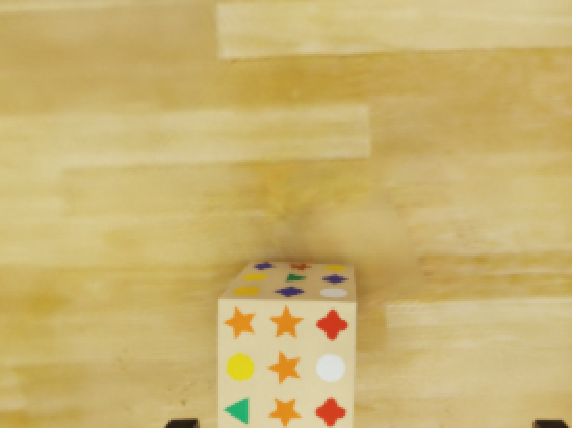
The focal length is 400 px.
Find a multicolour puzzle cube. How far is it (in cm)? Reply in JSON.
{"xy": [306, 383], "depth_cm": 16.3}
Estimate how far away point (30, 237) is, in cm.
21.7
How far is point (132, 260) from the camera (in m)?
0.218
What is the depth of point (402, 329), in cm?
22.0
